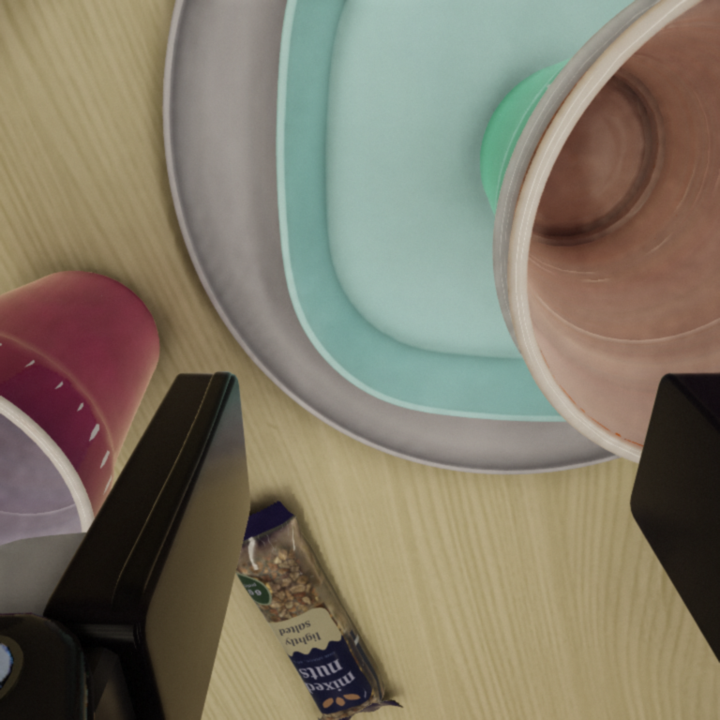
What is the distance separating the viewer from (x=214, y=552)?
6.2 centimetres

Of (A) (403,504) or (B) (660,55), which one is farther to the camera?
(A) (403,504)

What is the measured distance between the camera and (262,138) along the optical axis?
8.95 inches

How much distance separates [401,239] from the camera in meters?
0.237

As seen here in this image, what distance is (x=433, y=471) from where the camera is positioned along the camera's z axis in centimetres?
29.4

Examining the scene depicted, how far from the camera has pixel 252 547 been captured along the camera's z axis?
0.297 meters

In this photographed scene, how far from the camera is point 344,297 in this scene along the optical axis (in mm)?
246

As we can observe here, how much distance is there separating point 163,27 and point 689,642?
1.275 ft

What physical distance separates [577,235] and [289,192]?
103mm

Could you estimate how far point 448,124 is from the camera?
0.719 feet

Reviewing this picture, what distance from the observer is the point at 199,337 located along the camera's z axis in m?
0.265

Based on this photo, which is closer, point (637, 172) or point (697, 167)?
point (697, 167)

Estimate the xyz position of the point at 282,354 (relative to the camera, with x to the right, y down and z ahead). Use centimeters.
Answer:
(-3.2, -0.2, 25.8)

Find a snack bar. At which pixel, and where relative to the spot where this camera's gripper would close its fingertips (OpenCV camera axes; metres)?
(308,600), offset (-0.036, 0.111, 0.229)

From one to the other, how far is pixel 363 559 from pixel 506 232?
0.785ft

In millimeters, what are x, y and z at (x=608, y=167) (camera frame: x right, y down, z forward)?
(84, -65, 212)

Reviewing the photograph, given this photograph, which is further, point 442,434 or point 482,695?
point 482,695

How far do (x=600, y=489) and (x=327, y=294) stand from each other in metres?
0.166
